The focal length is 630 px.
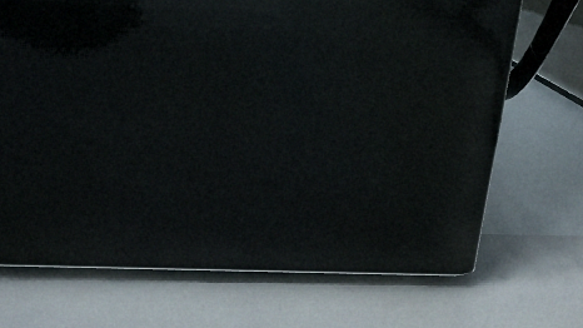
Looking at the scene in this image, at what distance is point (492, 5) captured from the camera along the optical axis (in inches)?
5.07

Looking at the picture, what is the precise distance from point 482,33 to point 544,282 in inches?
2.72

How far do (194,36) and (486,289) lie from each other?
9.3 cm

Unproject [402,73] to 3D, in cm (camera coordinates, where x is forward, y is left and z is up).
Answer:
(13.3, -2.4, 1.9)

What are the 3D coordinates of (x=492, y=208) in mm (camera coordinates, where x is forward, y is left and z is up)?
(200, -65, -14)

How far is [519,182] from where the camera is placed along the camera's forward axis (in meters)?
0.222

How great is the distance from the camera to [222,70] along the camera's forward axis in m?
0.132

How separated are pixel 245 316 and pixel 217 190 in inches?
1.13

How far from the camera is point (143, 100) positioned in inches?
5.27

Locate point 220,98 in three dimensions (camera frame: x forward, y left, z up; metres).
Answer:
(0.134, 0.015, 0.014)

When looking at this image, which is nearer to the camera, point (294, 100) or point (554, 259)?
point (294, 100)

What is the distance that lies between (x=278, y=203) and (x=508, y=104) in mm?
215

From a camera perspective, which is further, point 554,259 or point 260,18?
point 554,259

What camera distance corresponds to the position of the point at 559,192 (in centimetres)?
21.6

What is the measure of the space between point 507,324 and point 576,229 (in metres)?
0.063

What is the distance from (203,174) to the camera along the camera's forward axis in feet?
0.461

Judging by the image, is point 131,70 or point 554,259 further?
point 554,259

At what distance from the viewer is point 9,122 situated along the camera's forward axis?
0.135 m

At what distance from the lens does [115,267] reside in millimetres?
150

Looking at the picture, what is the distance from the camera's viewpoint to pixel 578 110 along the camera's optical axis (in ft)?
1.040
